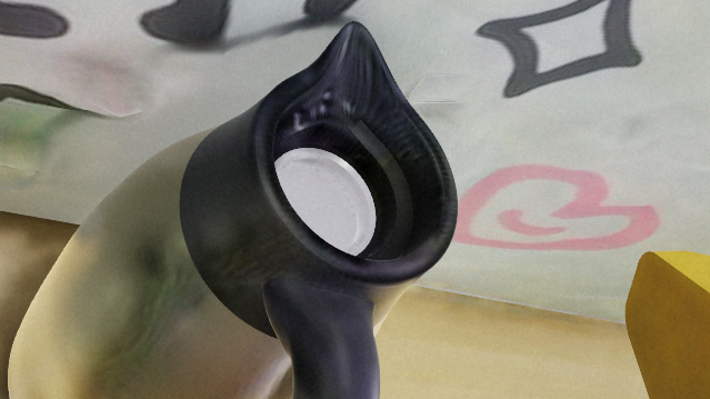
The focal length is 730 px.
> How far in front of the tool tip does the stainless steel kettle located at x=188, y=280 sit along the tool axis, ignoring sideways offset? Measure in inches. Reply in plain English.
3.9 in from the fingertips.
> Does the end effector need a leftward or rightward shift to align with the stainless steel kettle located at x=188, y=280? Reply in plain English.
Looks like left.
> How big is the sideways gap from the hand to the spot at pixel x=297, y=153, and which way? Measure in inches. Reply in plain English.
I'd say 0.1 in to the right.
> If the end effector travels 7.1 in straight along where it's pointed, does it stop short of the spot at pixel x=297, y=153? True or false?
false
